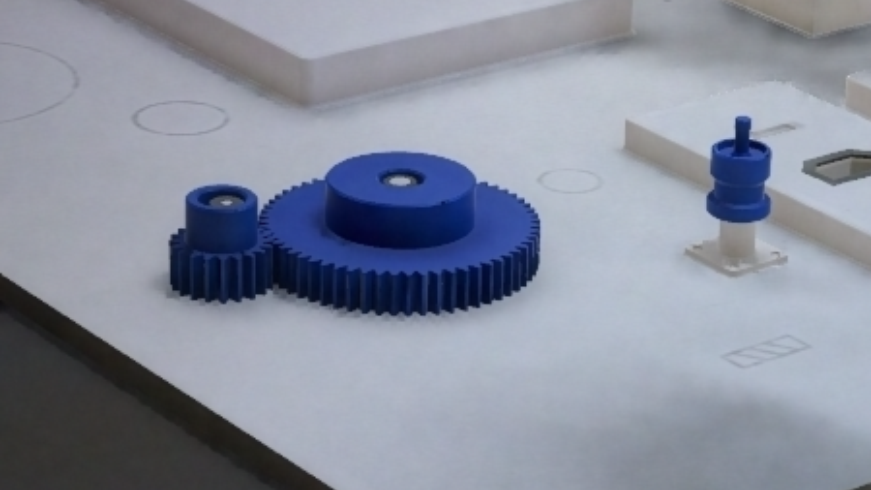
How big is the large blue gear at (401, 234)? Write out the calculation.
Physical size ~ 5.9 cm
Endpoints: (273, 234), (540, 234)
Size in the image = 540 - 273 = 267 px
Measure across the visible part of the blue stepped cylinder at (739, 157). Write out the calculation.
Physical size ~ 2.4 cm
Endpoints: (739, 116), (739, 222)
Size in the image = 222 - 116 = 106 px
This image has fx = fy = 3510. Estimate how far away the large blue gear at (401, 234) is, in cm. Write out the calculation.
Distance = focal length * physical size / size in the image = 3510 * 5.9 / 267 = 77.6 cm
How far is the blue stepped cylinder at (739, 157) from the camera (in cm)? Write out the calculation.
Distance = focal length * physical size / size in the image = 3510 * 2.4 / 106 = 79.5 cm
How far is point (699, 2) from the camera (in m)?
0.96
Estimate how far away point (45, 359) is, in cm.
74.3
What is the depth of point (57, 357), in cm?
74.5
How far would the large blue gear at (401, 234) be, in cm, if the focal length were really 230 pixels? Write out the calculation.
Distance = focal length * physical size / size in the image = 230 * 5.9 / 267 = 5.1 cm
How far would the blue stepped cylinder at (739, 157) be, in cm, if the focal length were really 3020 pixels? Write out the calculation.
Distance = focal length * physical size / size in the image = 3020 * 2.4 / 106 = 68.4 cm
